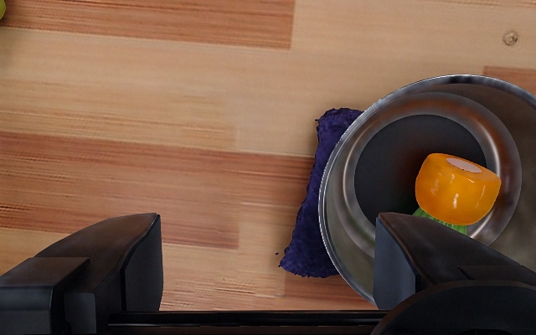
**Question:** pointing at the spot at pixel 299,272: required horizontal and vertical move
Measure in centimeters.
**Answer:** Right: 1.7cm, down: 5.7cm.

**Question:** how much sideways and how much vertical for the gripper to target the spot at pixel 390,130
Measure in centimeters.
**Answer:** Right: 6.4cm, up: 2.1cm.

**Question:** Where is the orange vegetable left-right relative to the gripper fingers, and how far? Measure in centimeters.
**Answer:** Right: 9.0cm.

**Question:** Is the spot at pixel 504,146 less than 32cm from the gripper's fingertips?
**Answer:** Yes.

**Question:** Would the orange vegetable remain out ahead of the end effector after it moves 20cm forward?
**Answer:** No.

